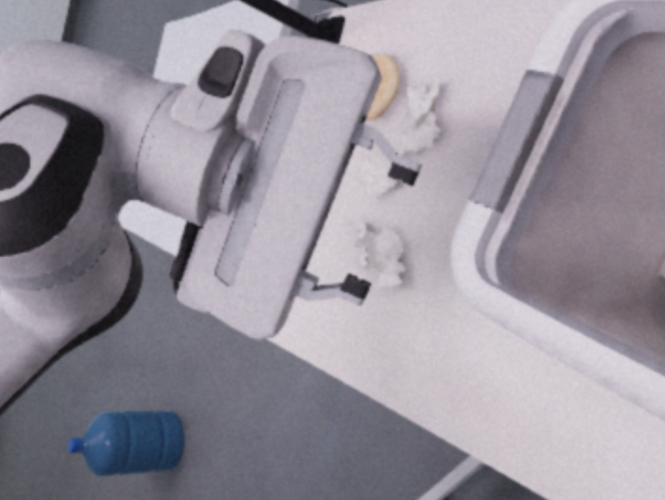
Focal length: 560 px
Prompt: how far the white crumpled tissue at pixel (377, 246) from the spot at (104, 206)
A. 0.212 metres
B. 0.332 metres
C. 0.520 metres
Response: C

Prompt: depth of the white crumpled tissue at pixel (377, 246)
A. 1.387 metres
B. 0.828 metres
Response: B

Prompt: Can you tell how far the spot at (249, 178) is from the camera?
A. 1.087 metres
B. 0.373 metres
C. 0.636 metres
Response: B

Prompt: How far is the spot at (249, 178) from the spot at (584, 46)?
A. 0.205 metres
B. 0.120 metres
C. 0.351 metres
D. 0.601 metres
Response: A

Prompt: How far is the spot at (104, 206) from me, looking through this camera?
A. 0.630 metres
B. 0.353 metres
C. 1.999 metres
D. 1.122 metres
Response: B

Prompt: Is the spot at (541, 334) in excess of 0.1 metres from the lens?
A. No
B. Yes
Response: B

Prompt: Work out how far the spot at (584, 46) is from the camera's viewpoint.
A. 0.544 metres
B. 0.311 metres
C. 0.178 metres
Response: B

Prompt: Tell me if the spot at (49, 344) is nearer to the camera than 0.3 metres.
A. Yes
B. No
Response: B

